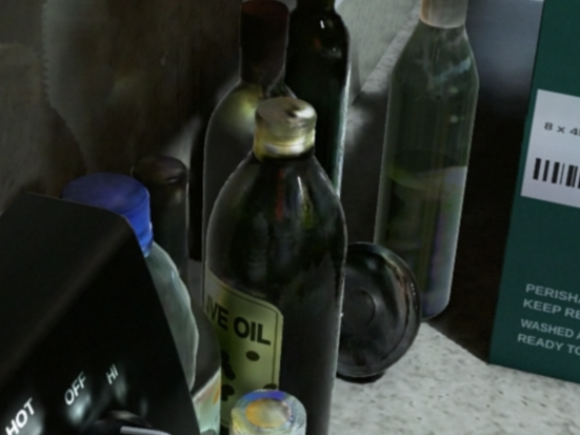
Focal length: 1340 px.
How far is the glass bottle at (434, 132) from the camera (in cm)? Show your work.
Physical span ≈ 6.1 cm
Edges: (385, 126), (471, 137)
Apparent span = √((471 - 385)² + (137 - 126)²) = 87 px
Depth = focal length × physical span / apparent span = 1340 × 6.1 / 87 = 94.0 cm
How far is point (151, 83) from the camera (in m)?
0.777
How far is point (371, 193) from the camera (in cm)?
116.0
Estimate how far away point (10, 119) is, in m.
0.615
